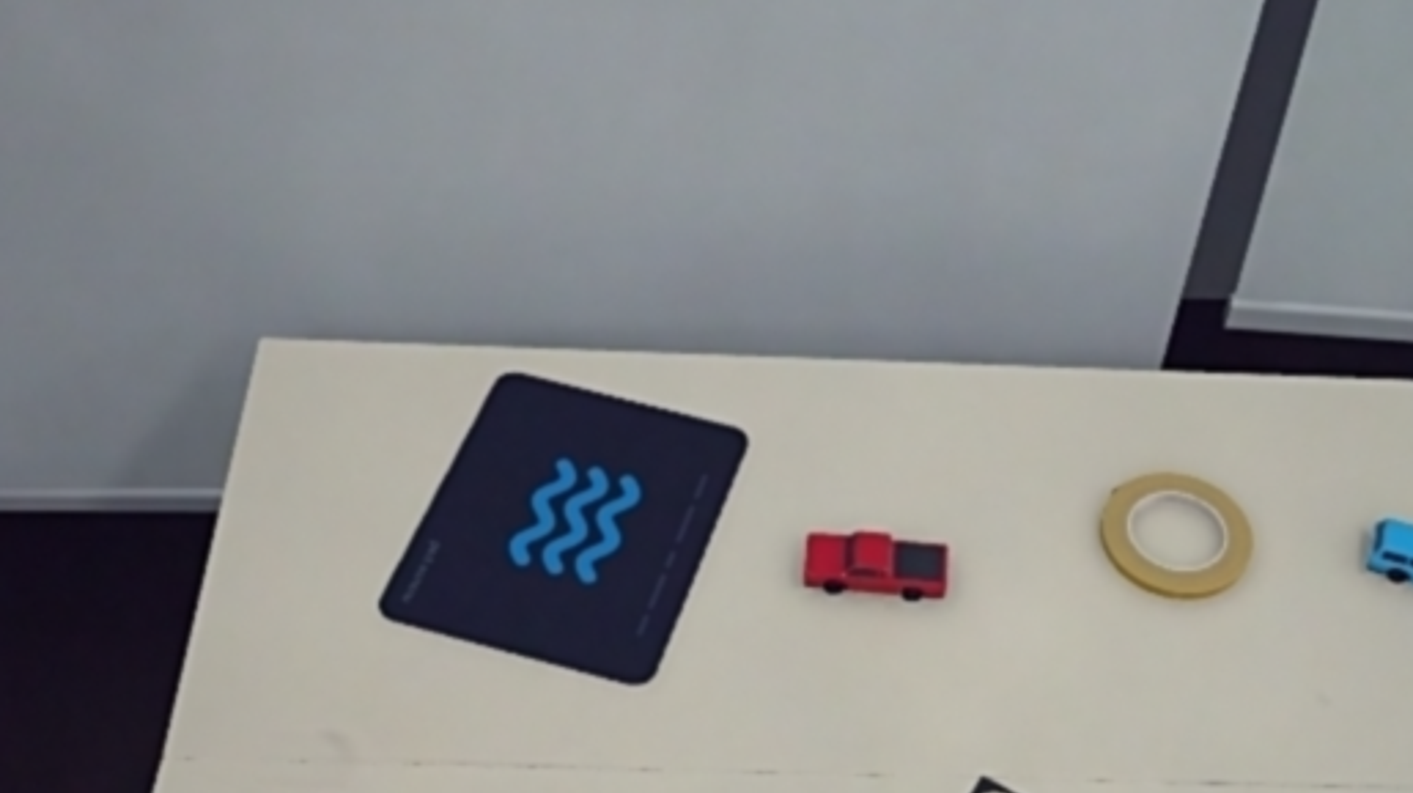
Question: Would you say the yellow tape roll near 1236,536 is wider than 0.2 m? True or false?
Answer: false

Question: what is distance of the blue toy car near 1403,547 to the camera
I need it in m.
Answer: It's 1.53 m away.

